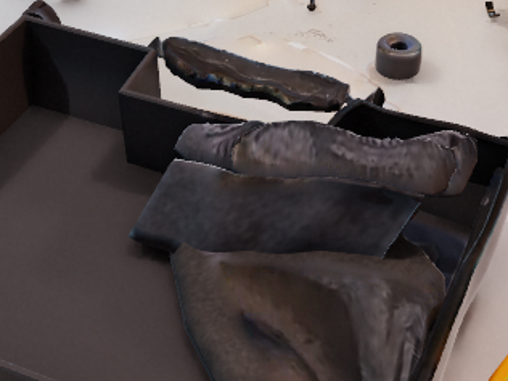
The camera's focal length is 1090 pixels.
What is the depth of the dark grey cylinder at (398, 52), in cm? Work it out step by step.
True size ≈ 2.9 cm
Opposite edges: (398, 32), (398, 80)
Size in the image = 80 − 32 = 48 px
Distance = focal length × true size ÷ size in the image = 1090 × 2.9 ÷ 48 = 65.9 cm
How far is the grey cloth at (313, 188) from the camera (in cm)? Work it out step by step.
True size ≈ 13.9 cm
Opposite edges: (157, 185), (462, 192)
Size in the image = √((462 − 157)² + (192 − 185)²) = 305 px
Distance = focal length × true size ÷ size in the image = 1090 × 13.9 ÷ 305 = 49.7 cm
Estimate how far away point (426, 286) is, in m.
0.469
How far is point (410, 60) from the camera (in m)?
0.615
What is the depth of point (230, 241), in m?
0.486
